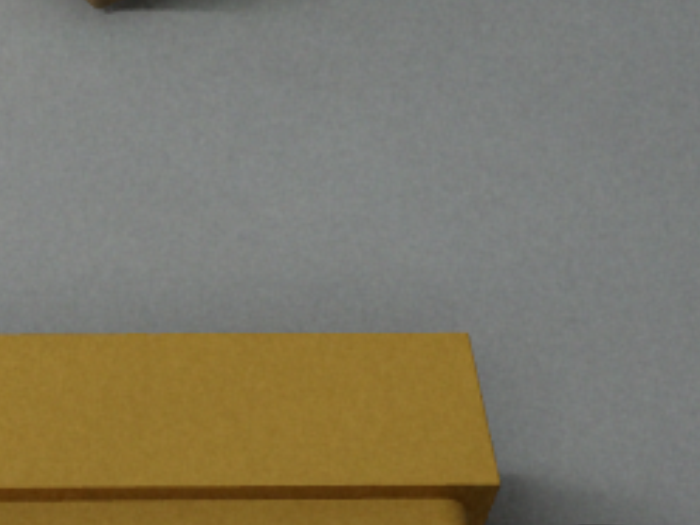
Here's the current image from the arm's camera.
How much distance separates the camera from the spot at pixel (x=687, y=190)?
The spot at pixel (x=687, y=190) sits about 0.184 meters away.
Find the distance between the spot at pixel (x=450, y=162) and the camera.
The spot at pixel (x=450, y=162) sits about 0.184 meters away.
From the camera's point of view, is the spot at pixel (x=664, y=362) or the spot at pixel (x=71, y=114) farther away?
My answer is the spot at pixel (x=71, y=114).
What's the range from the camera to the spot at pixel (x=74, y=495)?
Roughly 0.101 meters from the viewpoint.
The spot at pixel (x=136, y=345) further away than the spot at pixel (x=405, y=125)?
no
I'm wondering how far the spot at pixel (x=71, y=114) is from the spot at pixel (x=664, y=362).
The distance is about 0.112 meters.
